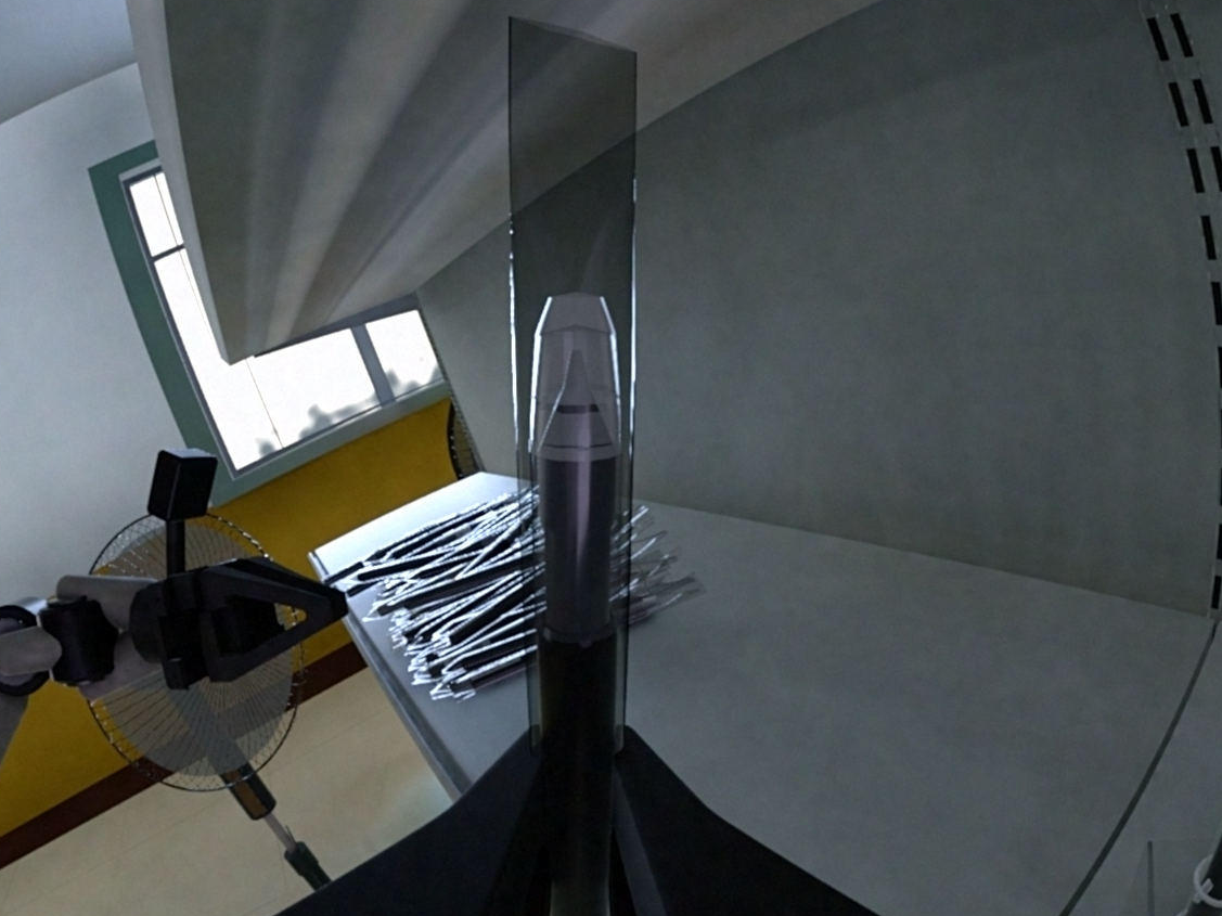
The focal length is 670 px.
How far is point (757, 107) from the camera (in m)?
0.294
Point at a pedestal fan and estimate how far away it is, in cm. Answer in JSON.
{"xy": [243, 722], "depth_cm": 98.5}
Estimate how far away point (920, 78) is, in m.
0.213
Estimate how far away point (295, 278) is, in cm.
44.8
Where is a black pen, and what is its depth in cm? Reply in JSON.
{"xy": [564, 422], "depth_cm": 5.8}
